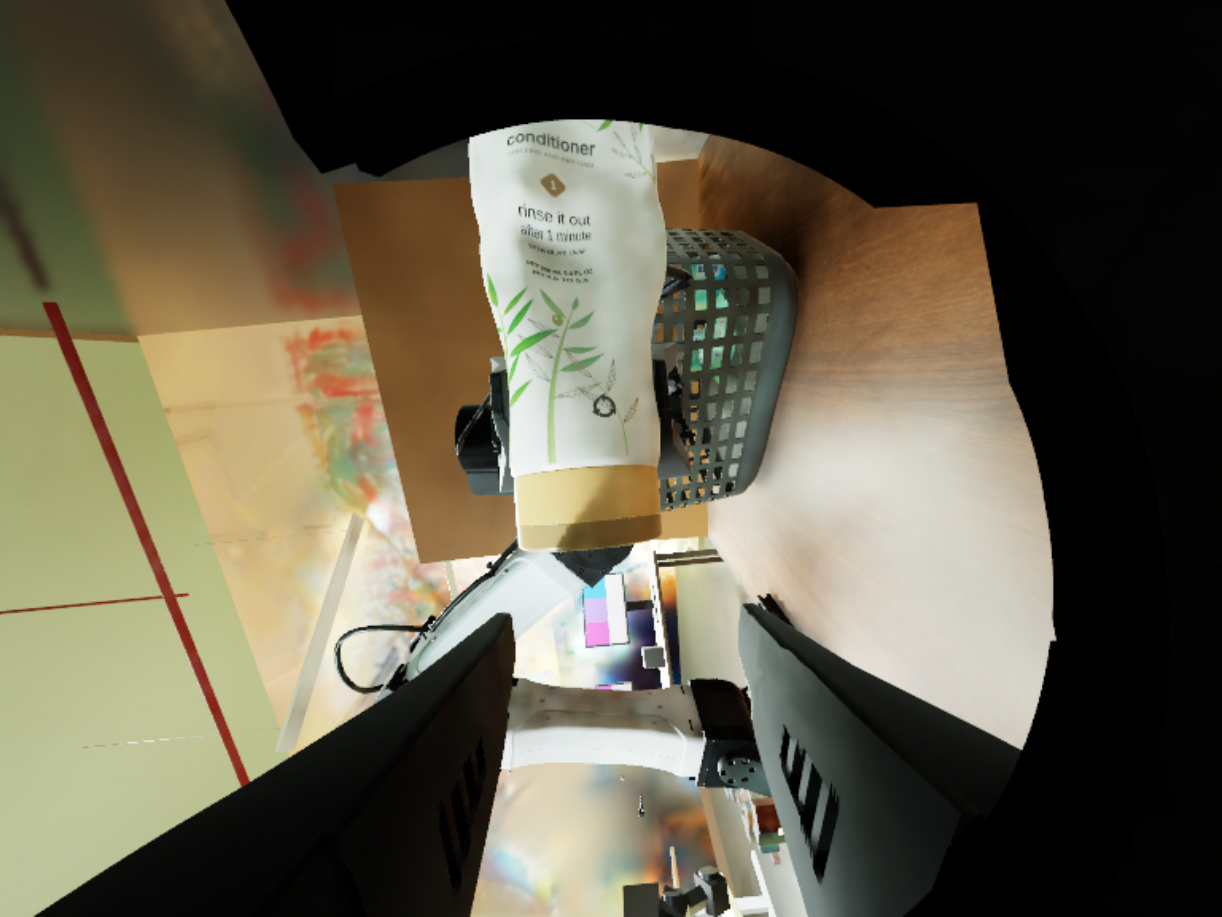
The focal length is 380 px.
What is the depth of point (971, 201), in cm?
1.3
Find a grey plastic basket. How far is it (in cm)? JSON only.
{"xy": [734, 409], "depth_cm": 47.5}
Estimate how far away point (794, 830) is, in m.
0.069
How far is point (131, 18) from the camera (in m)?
0.414
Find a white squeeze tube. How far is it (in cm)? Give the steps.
Location: (544, 177)
Edges: (503, 344), (652, 325)
Span in the image = √((652 − 503)² + (344 − 325)²) = 150 px
Real span ≈ 4.7 cm
Distance = focal length × real span / span in the image = 380 × 4.7 / 150 = 11.9 cm
